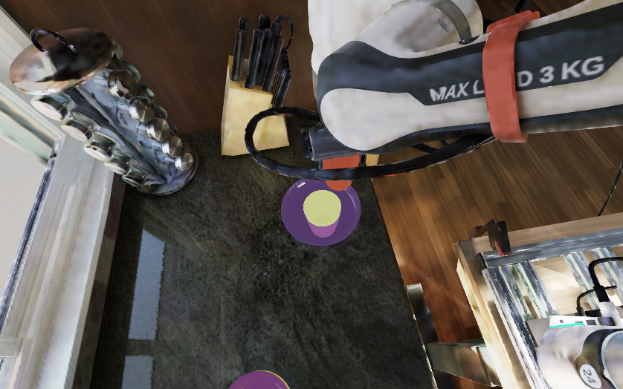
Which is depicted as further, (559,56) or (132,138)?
(132,138)

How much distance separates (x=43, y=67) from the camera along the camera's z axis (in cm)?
46.6

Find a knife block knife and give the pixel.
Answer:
[250, 81]

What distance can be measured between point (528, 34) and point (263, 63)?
1.678 ft

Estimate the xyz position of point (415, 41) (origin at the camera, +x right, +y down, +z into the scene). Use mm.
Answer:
(82, -118, 222)

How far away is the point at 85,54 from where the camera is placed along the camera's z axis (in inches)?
18.88

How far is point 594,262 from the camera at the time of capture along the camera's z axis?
62.2 centimetres

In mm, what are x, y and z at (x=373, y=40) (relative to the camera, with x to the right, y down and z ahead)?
(49, -119, 222)

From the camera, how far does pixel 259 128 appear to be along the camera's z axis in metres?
0.701

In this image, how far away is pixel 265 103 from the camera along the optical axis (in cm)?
63.7

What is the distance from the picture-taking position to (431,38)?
8.95 inches

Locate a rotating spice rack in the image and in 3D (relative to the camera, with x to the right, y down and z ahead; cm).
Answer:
(63, 63), at (-39.4, -20.9, 46.9)

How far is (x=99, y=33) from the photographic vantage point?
0.512 metres

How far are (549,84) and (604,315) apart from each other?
0.713m

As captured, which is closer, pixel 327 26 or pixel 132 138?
pixel 327 26

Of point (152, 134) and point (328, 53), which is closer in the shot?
point (328, 53)

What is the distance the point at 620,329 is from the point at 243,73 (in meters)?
0.838

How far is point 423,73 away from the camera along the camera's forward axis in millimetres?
182

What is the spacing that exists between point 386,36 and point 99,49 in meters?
0.504
